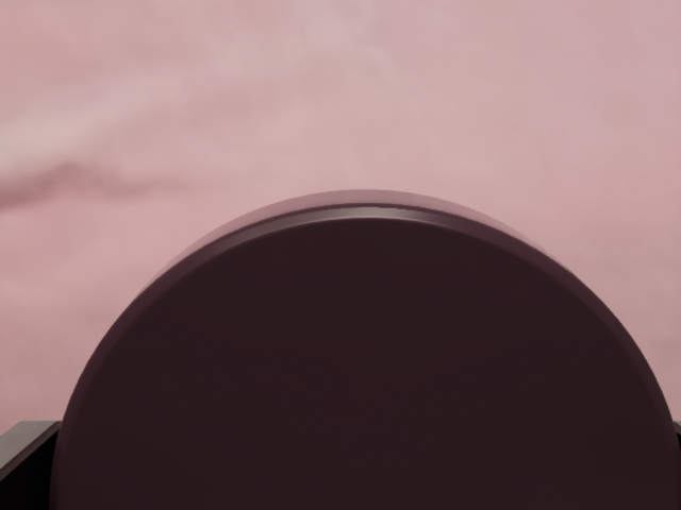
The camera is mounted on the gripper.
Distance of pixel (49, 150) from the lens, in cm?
22.3 centimeters
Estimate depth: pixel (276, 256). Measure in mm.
80 millimeters
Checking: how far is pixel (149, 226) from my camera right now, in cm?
22.8 centimeters
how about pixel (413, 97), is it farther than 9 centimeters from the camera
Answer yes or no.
yes
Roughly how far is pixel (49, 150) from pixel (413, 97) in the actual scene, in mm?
122 millimeters
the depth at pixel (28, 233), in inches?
9.0 inches
